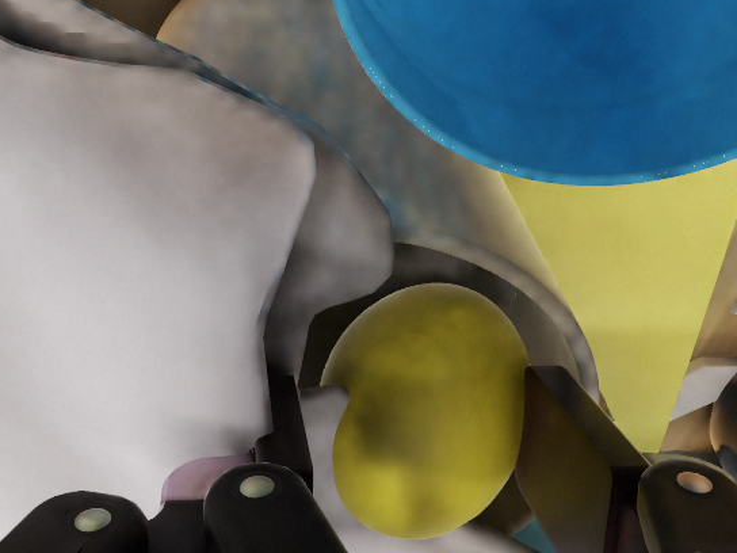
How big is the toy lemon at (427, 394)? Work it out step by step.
Physical span ~ 4.2 cm
Edge pixels: (411, 286), (449, 532)
Apparent span = sqrt((449 - 411)**2 + (532 - 286)**2) = 249 px
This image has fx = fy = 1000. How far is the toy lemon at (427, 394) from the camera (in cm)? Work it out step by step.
Depth = focal length * physical span / apparent span = 1000 * 4.2 / 249 = 16.9 cm
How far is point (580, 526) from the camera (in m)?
0.138
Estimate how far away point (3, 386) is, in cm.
15.5
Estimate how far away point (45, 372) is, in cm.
14.8
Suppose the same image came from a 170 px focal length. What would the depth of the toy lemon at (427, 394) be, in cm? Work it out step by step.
Depth = focal length * physical span / apparent span = 170 * 4.2 / 249 = 2.9 cm
